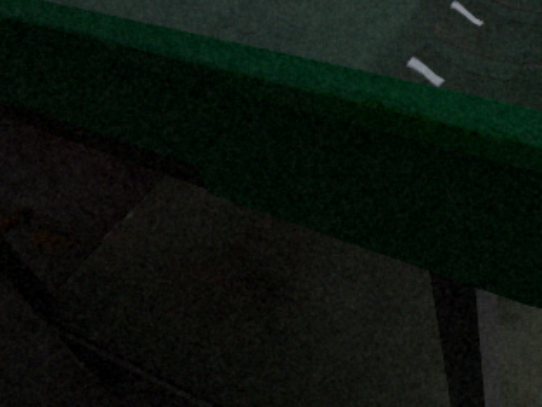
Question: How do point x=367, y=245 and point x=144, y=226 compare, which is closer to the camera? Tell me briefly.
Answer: Out of point x=367, y=245 and point x=144, y=226, closest to the camera is point x=367, y=245.

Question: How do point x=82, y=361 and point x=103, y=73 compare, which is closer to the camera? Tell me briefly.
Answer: Out of point x=82, y=361 and point x=103, y=73, closest to the camera is point x=103, y=73.

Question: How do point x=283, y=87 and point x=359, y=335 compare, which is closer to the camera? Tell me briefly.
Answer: Out of point x=283, y=87 and point x=359, y=335, closest to the camera is point x=283, y=87.

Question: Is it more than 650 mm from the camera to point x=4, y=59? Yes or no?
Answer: no

